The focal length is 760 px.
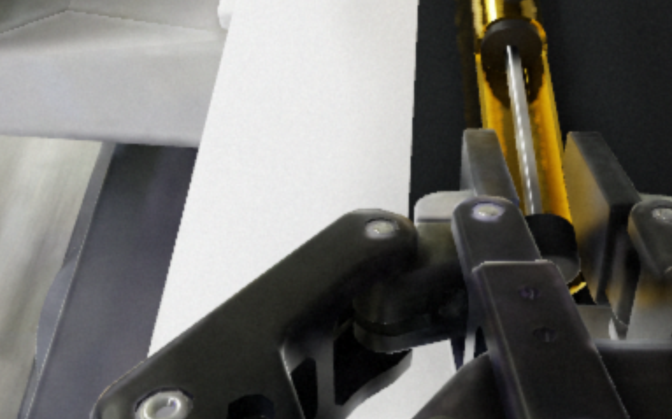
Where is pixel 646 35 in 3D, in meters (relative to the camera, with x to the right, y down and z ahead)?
(0.090, -0.050, 0.210)

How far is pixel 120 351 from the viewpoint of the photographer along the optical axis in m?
0.36

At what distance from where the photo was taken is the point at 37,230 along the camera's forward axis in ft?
4.59

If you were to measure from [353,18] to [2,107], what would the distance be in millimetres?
149

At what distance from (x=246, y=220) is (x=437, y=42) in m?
0.07

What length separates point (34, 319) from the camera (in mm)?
1302

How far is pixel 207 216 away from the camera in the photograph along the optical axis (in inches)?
7.31

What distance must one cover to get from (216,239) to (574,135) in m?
0.09

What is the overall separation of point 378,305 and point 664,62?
5.17 inches

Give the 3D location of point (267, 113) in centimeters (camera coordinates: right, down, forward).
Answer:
(-1.8, -2.6, 20.2)

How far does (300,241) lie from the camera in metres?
0.18

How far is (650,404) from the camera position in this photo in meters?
0.09

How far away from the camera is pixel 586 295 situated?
0.17m

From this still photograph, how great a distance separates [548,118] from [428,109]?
33mm

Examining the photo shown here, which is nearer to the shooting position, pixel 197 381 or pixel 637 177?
pixel 197 381

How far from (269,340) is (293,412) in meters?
0.01

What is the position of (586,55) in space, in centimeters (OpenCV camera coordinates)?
(7.1, -4.4, 20.7)

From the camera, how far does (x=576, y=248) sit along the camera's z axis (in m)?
0.15

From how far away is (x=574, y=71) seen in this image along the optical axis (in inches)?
8.01
